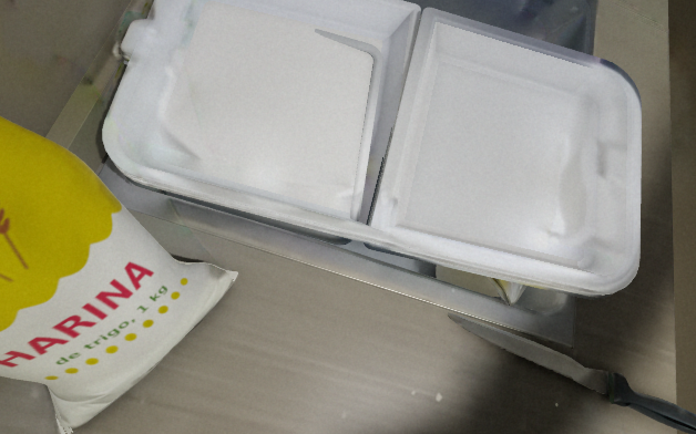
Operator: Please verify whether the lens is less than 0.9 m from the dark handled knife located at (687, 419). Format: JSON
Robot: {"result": true}
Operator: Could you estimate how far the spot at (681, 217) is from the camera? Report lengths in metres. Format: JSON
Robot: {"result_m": 1.707}
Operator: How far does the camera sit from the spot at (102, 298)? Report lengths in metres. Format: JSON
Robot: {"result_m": 0.221}
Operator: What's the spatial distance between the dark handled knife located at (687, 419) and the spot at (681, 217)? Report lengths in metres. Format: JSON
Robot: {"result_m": 1.761}
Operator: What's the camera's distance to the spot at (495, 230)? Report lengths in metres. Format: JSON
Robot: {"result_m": 0.380}
